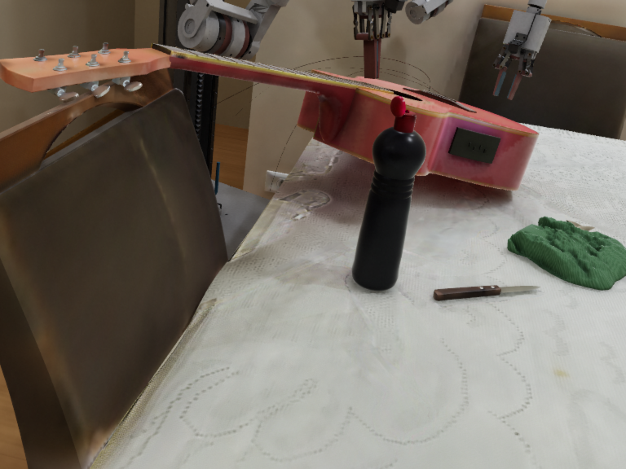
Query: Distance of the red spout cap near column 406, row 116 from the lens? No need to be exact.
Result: Depth: 87 cm.
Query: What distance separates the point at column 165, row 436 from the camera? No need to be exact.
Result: Depth: 66 cm.
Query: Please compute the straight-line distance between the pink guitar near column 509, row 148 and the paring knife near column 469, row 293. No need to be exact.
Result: Around 38 cm, point to point.
